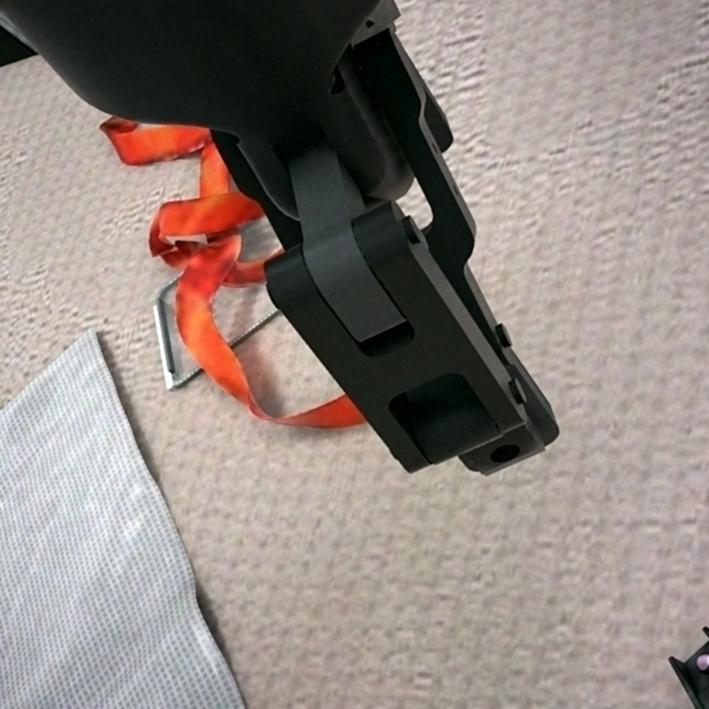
1. the depth at pixel column 286, row 232?
roughly 306 mm
2. What is the depth value of pixel column 38, row 591?
roughly 618 mm
3. Need the farther of pixel column 421, row 400 and pixel column 234, row 212 from the camera.
pixel column 234, row 212
4. How far off is pixel column 298, row 696 from whoever took this picture?
roughly 512 mm
